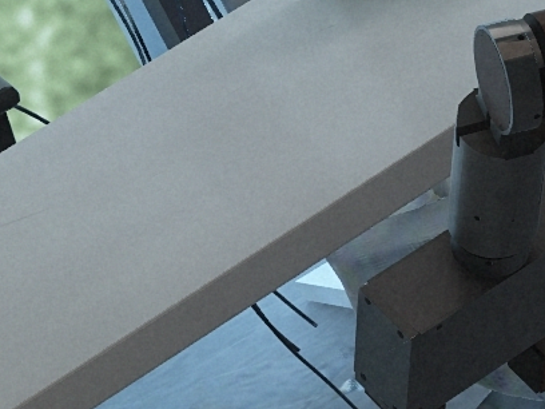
depth at the spot at (470, 187): 1.82 meters
sensor-to-spot at (10, 199) distance: 2.50 meters
range the spot at (446, 269) to the spot at (10, 199): 0.68 meters
